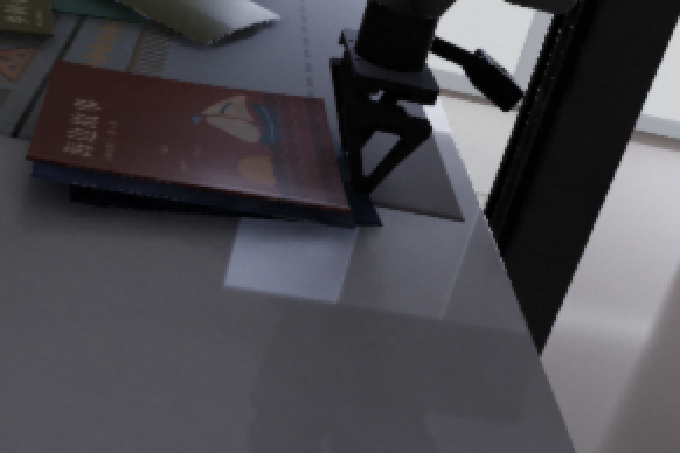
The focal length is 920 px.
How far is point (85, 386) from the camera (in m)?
0.47
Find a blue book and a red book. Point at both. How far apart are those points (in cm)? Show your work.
Blue book: pixel (40, 169), depth ≈ 60.4 cm
Red book: pixel (120, 141), depth ≈ 67.1 cm
Offset in the image plane ≈ 3.7 cm
Depth offset = 67.1 − 60.4 = 6.7 cm
Straight-line distance = √(offset in the image plane² + depth offset²) = √(3.7² + 6.7²) = 7.7 cm
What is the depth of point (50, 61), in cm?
80.6
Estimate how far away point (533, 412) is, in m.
0.55
